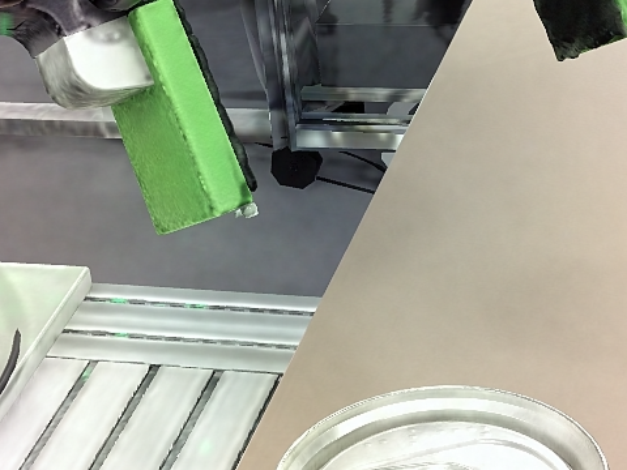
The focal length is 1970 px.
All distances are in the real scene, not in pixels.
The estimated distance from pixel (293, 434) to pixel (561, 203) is sixteen centimetres.
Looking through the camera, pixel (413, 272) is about sixty-five centimetres away.
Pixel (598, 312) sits sixty-two centimetres from the camera.
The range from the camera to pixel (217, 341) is ninety centimetres.
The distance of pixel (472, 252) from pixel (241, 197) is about thirty-five centimetres.
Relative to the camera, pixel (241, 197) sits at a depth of thirty-two centimetres.
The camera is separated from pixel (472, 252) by sixty-six centimetres.
